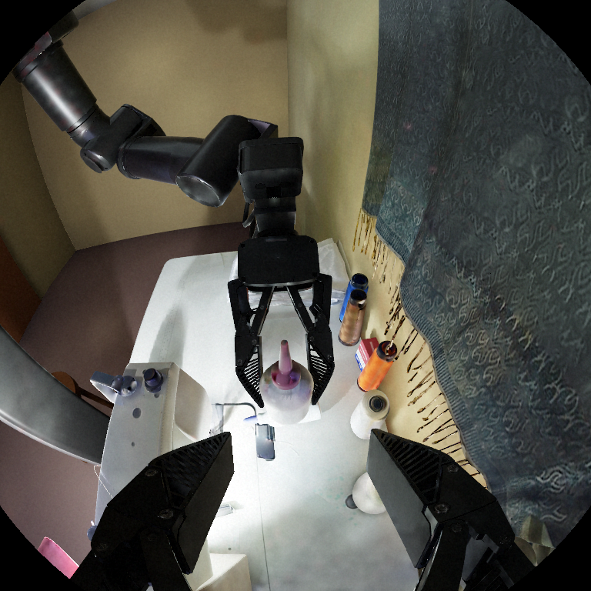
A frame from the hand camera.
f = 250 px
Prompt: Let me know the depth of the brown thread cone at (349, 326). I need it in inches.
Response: 18.7 inches.

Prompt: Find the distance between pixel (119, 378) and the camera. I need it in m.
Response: 0.198 meters.

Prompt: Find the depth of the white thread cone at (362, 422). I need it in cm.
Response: 33.5 centimeters.

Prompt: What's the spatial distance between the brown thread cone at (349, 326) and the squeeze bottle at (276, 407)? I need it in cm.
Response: 30.5 centimeters.

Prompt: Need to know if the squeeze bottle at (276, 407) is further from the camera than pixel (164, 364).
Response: Nope.

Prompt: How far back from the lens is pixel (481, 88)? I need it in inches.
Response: 4.0 inches.

